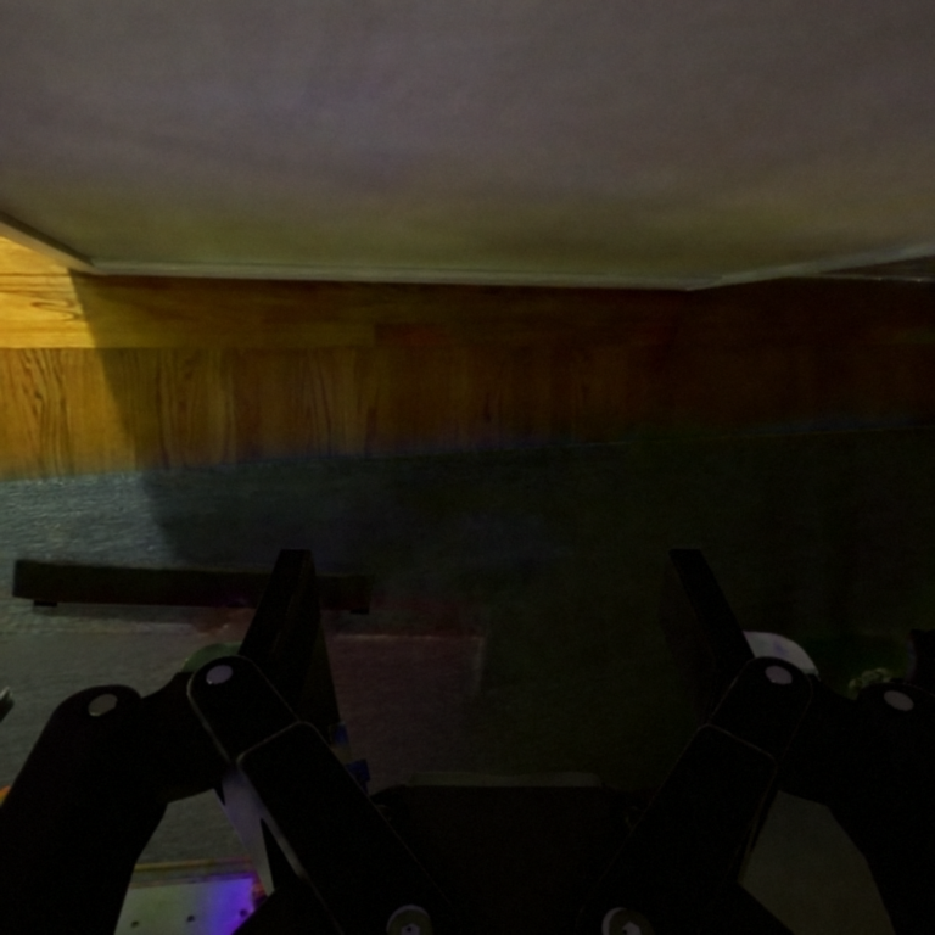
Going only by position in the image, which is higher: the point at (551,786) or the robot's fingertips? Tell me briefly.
In the image, the robot's fingertips appear higher than the point at (551,786).

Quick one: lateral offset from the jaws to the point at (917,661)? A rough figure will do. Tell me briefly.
Just about 0.21 m to the right.

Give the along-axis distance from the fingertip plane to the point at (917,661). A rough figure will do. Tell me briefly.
The point at (917,661) is 0.09 m ahead.

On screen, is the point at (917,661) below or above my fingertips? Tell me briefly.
The point at (917,661) appears below the fingertips in the photo.

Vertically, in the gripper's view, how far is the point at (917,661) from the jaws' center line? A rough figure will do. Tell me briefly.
0.13 m down in the tool frame.

